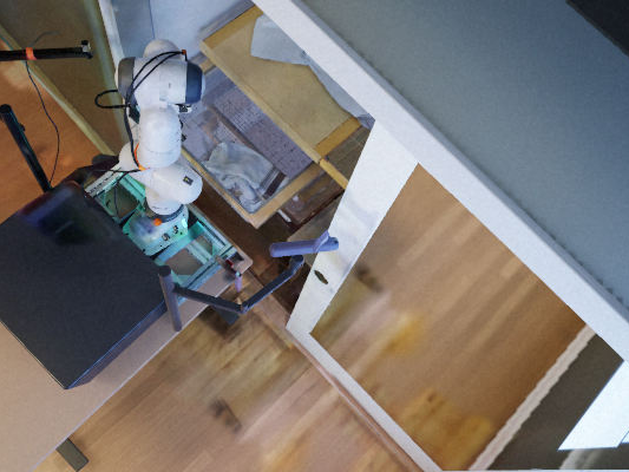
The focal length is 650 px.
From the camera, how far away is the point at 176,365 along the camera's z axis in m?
2.903

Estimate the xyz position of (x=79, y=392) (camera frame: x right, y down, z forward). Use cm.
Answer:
(-72.2, 48.1, 201.1)

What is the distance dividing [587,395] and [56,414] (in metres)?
1.502

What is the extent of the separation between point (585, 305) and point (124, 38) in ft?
5.003

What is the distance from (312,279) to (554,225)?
1283mm

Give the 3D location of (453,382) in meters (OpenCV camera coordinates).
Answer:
(0.399, 0.421, 1.867)

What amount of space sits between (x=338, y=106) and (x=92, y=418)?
5.498 feet

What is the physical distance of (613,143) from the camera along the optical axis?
2.615ft

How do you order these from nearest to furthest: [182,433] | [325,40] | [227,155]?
[325,40]
[227,155]
[182,433]

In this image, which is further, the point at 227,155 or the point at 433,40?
the point at 227,155

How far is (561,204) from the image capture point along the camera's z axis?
943 millimetres

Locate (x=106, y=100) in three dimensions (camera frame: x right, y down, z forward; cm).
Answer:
(-81.0, -52.7, 255.3)

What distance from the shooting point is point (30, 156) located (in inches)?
72.50

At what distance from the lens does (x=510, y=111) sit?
2.938 feet

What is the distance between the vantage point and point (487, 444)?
2.002 m

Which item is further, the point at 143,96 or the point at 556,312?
the point at 143,96

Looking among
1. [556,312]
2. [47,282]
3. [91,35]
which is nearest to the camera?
[556,312]

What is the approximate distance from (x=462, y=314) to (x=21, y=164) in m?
2.418

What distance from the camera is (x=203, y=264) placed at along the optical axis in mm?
2166

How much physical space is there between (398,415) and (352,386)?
0.986 feet

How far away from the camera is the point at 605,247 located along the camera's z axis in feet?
3.053

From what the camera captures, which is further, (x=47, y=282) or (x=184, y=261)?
(x=184, y=261)

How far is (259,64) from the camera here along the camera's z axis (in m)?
2.288
